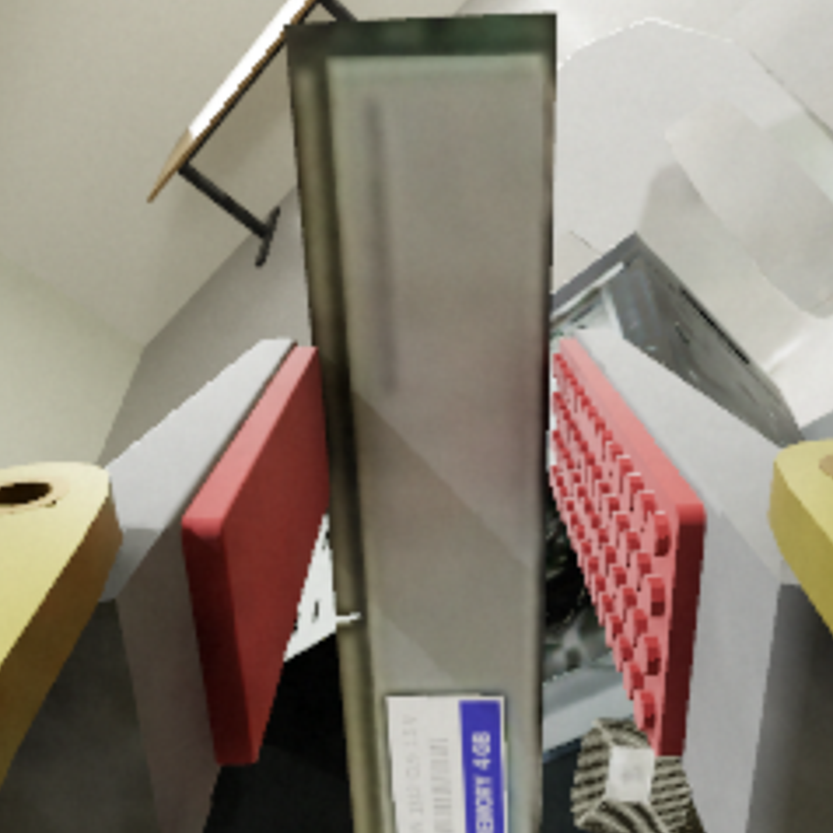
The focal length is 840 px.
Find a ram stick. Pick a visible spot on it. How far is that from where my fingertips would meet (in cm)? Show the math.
Where the fingertips would meet: pixel (437, 423), depth ≈ 11.2 cm
Ram stick: pixel (442, 369), depth ≈ 10.9 cm
Forward = object depth − fingertip depth = 10.9 − 11.2 = -0.3 cm
Right of the fingertips ≈ 0.1 cm
Down from the fingertips ≈ -0.7 cm
Straight-line distance = √(forward² + right² + down²) = √((-0.3)² + 0.1² + (-0.7)²) = 0.8 cm
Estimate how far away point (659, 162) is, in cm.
95.0
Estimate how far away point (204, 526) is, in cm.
5.8
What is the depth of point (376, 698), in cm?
12.9
